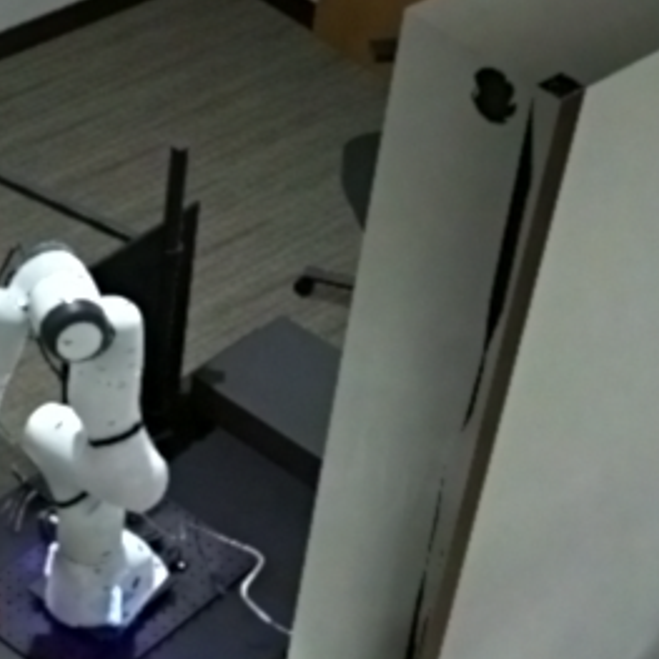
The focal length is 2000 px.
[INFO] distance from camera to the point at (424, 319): 6.1 feet.
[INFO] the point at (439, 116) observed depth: 5.7 feet.
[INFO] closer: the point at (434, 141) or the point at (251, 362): The point at (434, 141).
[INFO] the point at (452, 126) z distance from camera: 5.7 feet.
